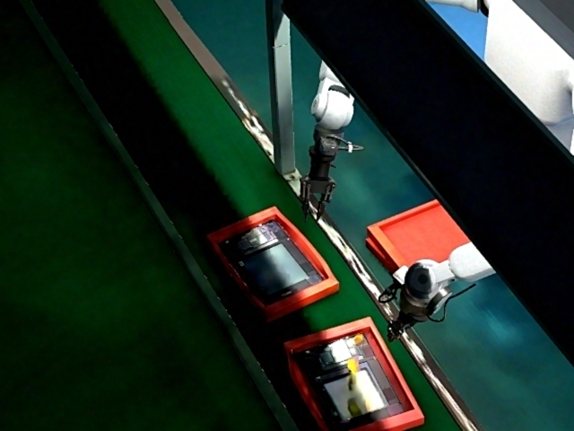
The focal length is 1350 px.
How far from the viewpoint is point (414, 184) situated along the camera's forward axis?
3.698m

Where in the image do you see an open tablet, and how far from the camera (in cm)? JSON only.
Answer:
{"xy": [361, 378], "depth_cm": 320.7}

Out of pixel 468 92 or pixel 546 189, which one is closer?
pixel 546 189

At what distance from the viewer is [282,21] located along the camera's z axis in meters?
3.386

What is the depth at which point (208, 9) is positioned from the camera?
14.096 ft

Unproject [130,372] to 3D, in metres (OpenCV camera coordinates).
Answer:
(-0.379, 0.379, 3.262)

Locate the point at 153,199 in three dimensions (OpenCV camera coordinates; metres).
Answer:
(-0.363, -0.043, 3.676)

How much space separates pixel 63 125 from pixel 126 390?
3.304ft

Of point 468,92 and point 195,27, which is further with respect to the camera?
point 195,27

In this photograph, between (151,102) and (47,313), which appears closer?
(47,313)

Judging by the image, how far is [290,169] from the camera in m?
3.735

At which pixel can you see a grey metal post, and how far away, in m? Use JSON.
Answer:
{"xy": [279, 137], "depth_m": 3.641}

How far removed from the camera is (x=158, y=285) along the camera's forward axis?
3.459 metres

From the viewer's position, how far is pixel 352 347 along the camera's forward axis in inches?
129.12

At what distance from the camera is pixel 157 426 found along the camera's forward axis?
3146mm

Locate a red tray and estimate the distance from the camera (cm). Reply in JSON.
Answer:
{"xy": [326, 337], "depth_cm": 329.1}

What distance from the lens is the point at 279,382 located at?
3.234 metres

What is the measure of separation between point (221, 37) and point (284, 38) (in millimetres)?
800

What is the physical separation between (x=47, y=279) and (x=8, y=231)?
221 mm

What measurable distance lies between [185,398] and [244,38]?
1.395 metres
